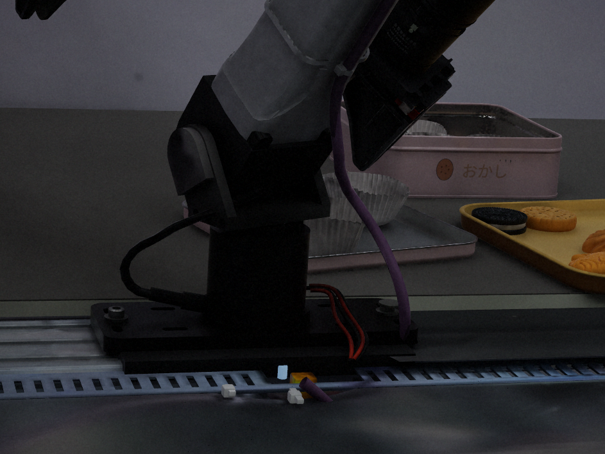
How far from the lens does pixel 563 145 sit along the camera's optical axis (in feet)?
5.428

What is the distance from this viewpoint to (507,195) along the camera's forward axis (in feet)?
4.505

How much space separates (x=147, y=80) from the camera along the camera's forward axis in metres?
1.688

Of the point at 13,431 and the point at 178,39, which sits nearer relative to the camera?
the point at 13,431

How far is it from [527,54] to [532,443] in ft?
3.459

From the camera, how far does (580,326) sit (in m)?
1.009

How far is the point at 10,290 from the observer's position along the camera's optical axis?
1.005 m

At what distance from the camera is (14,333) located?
923 millimetres

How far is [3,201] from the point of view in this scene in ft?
4.078

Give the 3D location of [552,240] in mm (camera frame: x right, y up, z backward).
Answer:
(204, -11, -1219)

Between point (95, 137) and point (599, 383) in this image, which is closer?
point (599, 383)

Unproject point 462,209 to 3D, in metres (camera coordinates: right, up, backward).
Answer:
(0.134, 0.015, -1.247)

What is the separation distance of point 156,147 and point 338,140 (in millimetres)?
643

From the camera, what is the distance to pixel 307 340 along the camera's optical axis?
916 mm

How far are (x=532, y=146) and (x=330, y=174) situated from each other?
221 millimetres

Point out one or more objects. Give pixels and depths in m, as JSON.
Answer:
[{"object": "orange round cookie", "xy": [564, 218], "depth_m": 1.247}]

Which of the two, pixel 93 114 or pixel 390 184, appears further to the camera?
pixel 93 114

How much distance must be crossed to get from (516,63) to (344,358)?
966 mm
